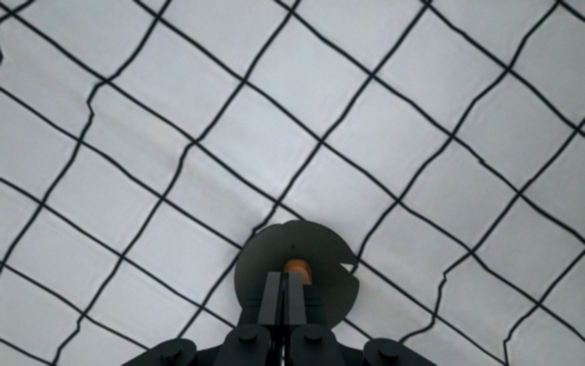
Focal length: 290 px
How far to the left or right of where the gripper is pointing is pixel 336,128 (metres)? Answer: Right: 0.024 m.
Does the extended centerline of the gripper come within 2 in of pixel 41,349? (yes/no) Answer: No.
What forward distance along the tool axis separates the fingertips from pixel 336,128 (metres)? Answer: 0.034 m.
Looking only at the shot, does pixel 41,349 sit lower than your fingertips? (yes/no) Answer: Yes.
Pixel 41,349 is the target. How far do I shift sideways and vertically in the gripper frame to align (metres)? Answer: Left: 0.131 m, down: 0.047 m.
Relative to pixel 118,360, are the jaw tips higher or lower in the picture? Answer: Higher.
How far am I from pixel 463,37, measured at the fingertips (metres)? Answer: 0.141 m.
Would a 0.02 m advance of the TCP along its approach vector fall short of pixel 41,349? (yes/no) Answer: Yes.
